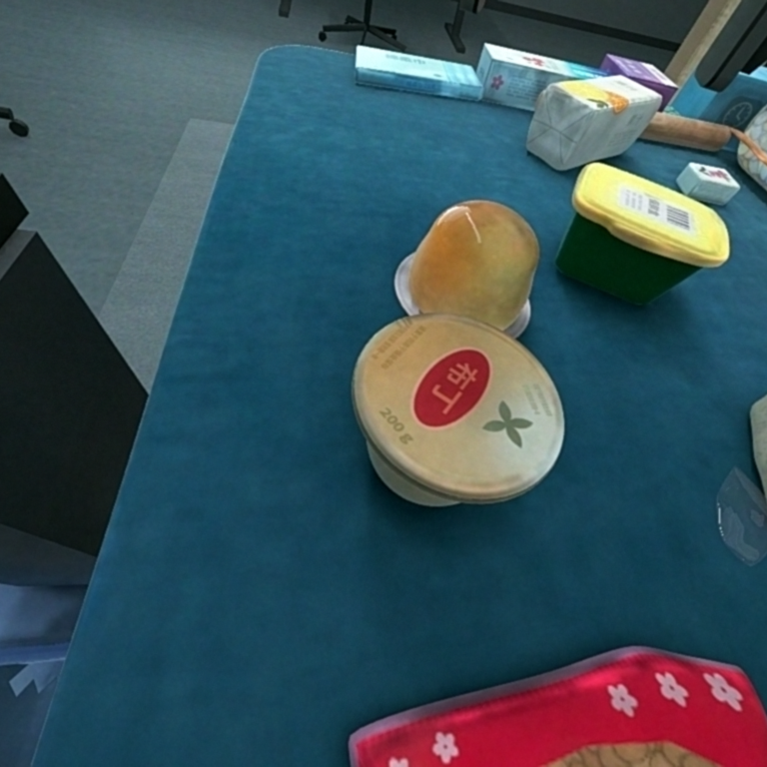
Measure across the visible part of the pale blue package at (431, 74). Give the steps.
True span ≈ 14.1 cm
Opposite edges: (355, 64), (480, 82)
Span in pixels = √((480 − 355)² + (82 − 64)²) = 126 px
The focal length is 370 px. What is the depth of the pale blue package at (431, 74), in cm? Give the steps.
Depth = focal length × true span / span in pixels = 370 × 14.1 / 126 = 41.4 cm
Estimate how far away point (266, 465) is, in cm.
15.7
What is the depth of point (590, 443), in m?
0.19
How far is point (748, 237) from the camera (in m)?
0.35
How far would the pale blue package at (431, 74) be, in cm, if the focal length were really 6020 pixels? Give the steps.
Depth = focal length × true span / span in pixels = 6020 × 14.1 / 126 = 673.7 cm
